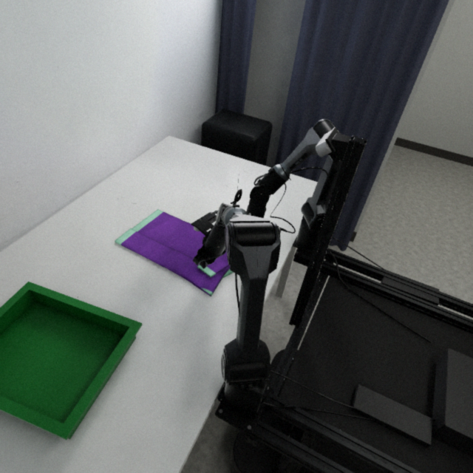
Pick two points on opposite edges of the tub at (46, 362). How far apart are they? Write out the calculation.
True size ≈ 29.9 cm
Opposite edges: (23, 421), (78, 300)
Apparent size = √((78 - 23)² + (421 - 300)²) = 133 px
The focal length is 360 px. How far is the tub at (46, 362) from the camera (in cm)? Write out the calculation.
Distance from the camera = focal length × true size / apparent size = 360 × 29.9 / 133 = 80.9 cm
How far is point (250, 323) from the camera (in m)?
0.69
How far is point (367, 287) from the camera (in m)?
1.21
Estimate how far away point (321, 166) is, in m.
2.09
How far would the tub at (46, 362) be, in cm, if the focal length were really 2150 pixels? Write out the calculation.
Distance from the camera = focal length × true size / apparent size = 2150 × 29.9 / 133 = 483.3 cm
